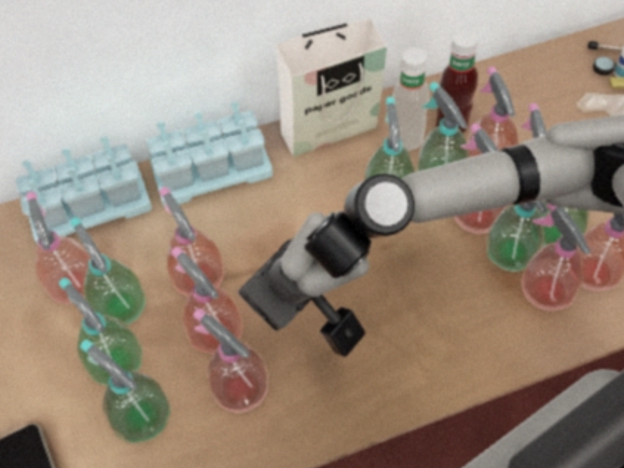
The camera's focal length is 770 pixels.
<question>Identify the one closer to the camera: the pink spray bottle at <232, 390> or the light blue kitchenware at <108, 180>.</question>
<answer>The pink spray bottle sits closer.</answer>
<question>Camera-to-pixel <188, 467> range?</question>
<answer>Estimated at 110.3 centimeters.</answer>
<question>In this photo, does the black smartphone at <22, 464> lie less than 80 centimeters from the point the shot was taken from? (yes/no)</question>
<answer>no</answer>
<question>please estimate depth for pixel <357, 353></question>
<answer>Approximately 119.0 centimeters.</answer>
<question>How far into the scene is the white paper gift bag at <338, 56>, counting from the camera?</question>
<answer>Depth: 131.0 centimeters.</answer>
